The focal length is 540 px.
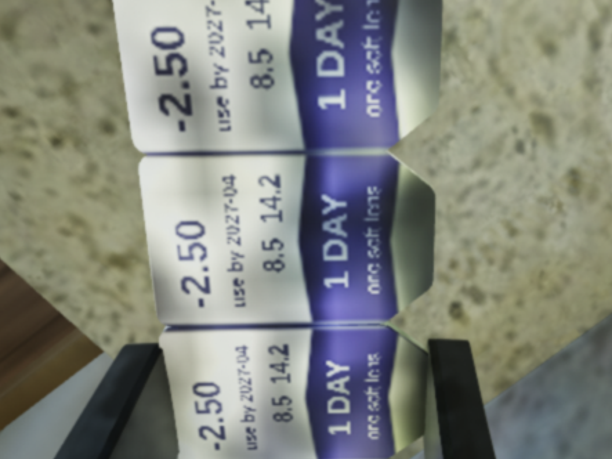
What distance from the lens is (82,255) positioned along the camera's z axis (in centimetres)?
16.2

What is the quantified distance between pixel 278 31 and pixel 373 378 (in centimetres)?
5.6

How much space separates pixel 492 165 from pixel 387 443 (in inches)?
3.62

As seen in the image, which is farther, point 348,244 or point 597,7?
point 597,7

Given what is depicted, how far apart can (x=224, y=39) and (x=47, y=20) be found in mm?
89

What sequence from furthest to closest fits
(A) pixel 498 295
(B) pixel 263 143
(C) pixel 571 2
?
1. (A) pixel 498 295
2. (C) pixel 571 2
3. (B) pixel 263 143

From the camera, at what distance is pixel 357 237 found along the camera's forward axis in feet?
0.270

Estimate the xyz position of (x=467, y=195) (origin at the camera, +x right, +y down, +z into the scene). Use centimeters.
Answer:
(4.9, -1.0, 15.8)

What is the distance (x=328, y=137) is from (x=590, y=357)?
136 mm

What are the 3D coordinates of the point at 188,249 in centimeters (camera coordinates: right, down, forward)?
(-1.7, 0.3, 8.6)

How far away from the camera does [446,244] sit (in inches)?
6.43

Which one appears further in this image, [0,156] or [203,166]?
[0,156]

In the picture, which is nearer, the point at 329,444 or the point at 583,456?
the point at 329,444

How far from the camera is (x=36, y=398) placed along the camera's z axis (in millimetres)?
1036

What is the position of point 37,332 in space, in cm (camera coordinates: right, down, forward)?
(-50.2, 19.2, 111.6)

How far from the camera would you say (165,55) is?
7.6cm

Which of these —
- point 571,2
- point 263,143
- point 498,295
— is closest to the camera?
point 263,143

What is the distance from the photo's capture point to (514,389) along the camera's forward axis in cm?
17.8

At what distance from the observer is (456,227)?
16.2 centimetres

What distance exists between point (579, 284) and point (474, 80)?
0.076 meters

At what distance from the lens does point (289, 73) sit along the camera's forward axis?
7.5cm

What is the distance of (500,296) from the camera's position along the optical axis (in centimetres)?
17.0
